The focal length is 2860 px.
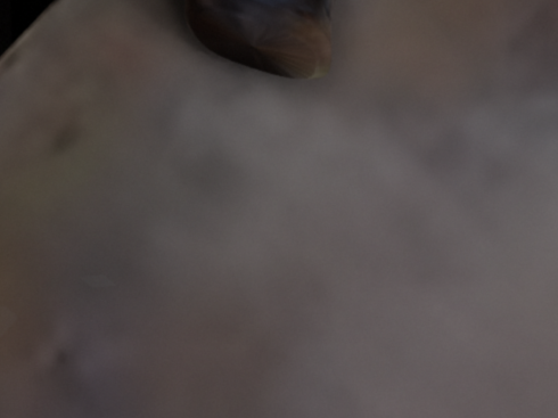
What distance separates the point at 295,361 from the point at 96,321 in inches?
1.35

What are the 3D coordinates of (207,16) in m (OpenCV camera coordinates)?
(-0.012, -0.033, 0.491)

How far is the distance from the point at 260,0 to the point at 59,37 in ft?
0.127

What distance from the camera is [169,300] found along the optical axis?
1.595 ft

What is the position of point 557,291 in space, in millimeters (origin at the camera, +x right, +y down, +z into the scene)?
(48, 14, 492)

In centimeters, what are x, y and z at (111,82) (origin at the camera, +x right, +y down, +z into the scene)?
(-2.9, -2.2, 49.8)

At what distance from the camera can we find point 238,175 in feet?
1.622

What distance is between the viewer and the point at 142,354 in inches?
19.01

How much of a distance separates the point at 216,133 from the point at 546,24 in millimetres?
62

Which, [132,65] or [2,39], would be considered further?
[2,39]

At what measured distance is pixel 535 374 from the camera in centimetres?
48.6

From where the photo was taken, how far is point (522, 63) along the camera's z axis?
0.505 m

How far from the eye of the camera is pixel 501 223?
49.5cm

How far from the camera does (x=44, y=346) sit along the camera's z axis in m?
0.482

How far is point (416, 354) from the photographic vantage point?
1.595 feet

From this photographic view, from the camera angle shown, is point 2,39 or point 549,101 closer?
point 549,101

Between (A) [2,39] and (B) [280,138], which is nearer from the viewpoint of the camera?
(B) [280,138]

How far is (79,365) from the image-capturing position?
0.481 metres

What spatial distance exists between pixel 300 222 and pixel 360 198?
0.038 feet

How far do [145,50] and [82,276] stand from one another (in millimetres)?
43
